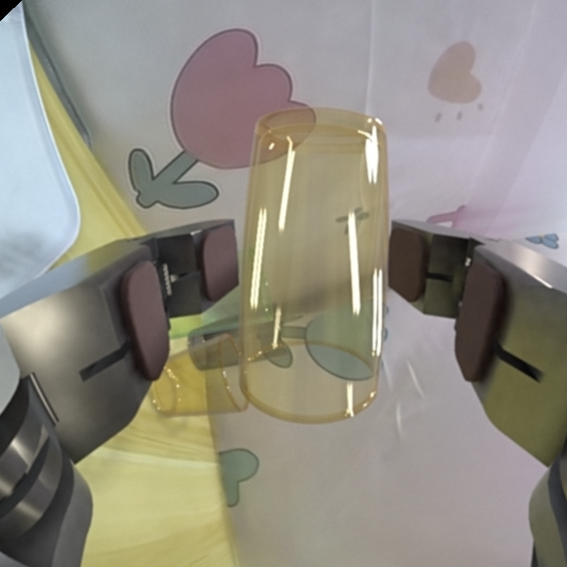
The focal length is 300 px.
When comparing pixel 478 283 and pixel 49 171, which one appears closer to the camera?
pixel 478 283

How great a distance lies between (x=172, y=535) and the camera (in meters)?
0.190

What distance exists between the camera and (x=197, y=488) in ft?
0.908

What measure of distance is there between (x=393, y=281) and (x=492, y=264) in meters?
0.071

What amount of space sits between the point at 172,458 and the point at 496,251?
1.059 ft

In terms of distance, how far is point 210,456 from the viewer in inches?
13.55

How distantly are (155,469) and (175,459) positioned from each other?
0.043 metres

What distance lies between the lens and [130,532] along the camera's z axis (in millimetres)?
149

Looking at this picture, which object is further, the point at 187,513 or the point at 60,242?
the point at 187,513

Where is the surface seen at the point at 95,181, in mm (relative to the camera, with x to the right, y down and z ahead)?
(-197, -112, 259)

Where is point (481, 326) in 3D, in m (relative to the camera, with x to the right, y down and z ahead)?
(0.046, 0.009, 0.059)

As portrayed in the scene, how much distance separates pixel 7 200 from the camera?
0.135 metres

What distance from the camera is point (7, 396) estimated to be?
2.6 cm

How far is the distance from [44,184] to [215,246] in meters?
0.183

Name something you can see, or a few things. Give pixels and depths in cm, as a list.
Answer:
- amber cup [307, 216]: 10.9 cm

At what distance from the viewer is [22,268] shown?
0.144 m

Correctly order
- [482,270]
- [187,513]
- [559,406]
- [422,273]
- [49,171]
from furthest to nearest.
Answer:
[187,513], [49,171], [422,273], [482,270], [559,406]

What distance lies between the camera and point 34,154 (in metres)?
0.162
